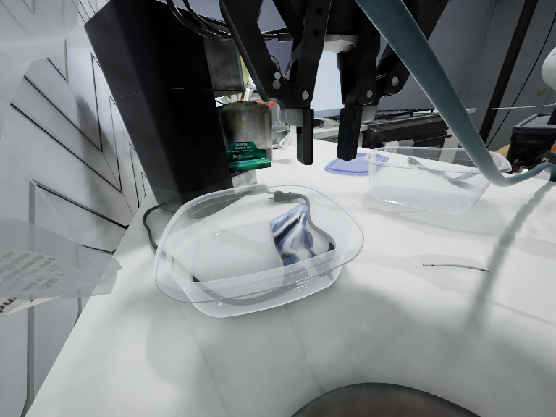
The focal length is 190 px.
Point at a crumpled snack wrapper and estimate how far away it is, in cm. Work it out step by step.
Location: (287, 243)
Edge pixels: (273, 239), (309, 231)
Apparent size = sqrt((309 - 273)**2 + (239 - 231)**2) = 37 px
True size ~ 4.1 cm
Distance from the camera = focal length * true size / apparent size = 190 * 4.1 / 37 = 21.1 cm
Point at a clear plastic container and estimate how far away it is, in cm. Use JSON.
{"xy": [431, 175], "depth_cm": 23.3}
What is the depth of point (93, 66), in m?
0.33
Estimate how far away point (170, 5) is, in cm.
17.7
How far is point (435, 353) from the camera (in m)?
0.12
